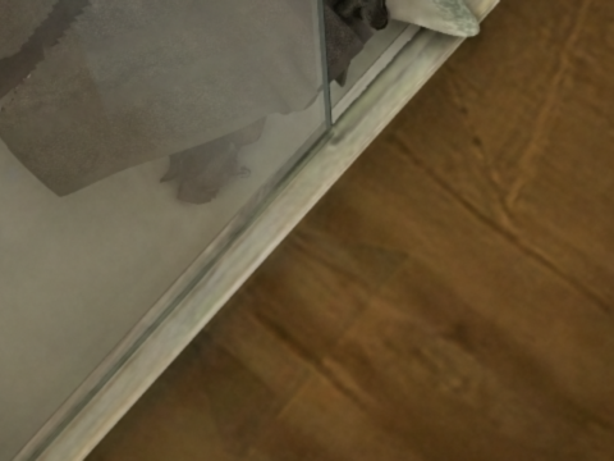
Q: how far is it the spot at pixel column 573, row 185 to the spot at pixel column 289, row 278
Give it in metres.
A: 0.34
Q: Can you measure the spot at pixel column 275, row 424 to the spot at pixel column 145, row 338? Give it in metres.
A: 0.18
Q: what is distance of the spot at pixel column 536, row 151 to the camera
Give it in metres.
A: 2.48
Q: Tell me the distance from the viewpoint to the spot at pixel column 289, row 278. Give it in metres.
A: 2.45
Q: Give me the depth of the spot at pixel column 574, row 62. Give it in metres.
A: 2.51
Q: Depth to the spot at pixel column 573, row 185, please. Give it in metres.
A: 2.47
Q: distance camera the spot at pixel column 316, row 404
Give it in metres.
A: 2.41
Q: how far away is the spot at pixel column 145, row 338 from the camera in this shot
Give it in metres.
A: 2.41
